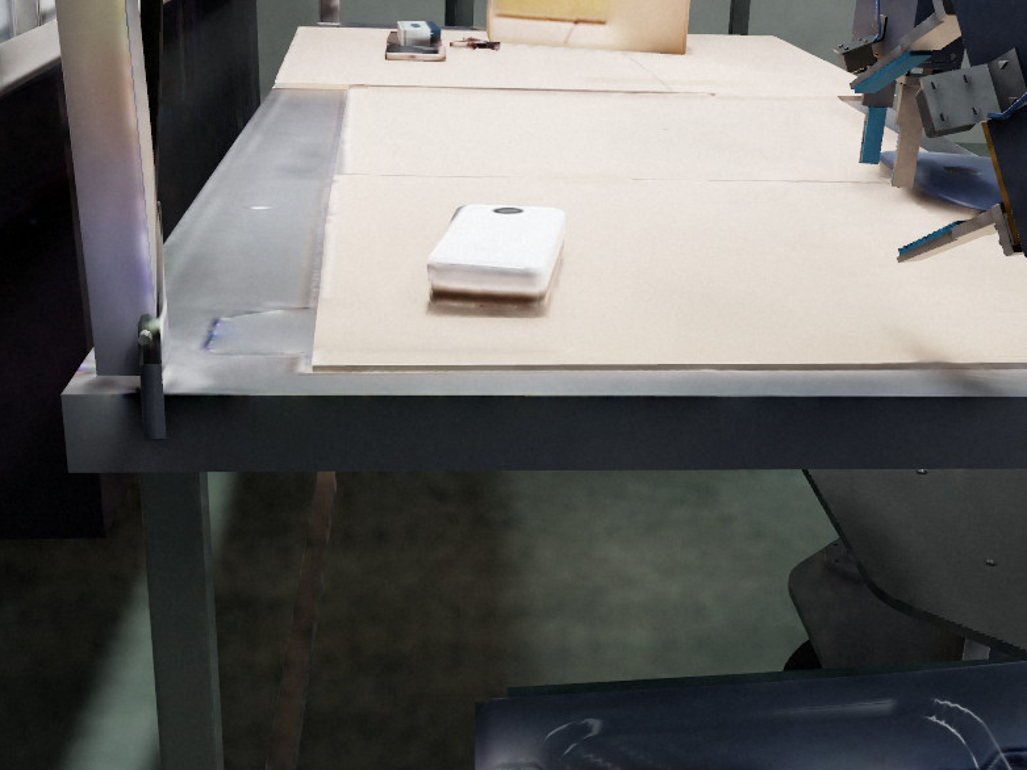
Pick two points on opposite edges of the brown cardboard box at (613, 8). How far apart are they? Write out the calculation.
True size ≈ 28.0 cm
Edges: (488, 0), (688, 14)
Size in the image = √((688 − 488)² + (14 − 0)²) = 200 px
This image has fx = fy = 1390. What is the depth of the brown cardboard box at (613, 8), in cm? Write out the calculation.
Depth = focal length × true size ÷ size in the image = 1390 × 28.0 ÷ 200 = 194.6 cm
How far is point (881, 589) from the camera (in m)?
1.165
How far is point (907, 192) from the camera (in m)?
1.149
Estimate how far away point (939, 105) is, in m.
0.652
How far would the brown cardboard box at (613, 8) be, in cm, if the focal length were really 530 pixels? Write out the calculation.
Depth = focal length × true size ÷ size in the image = 530 × 28.0 ÷ 200 = 74.2 cm
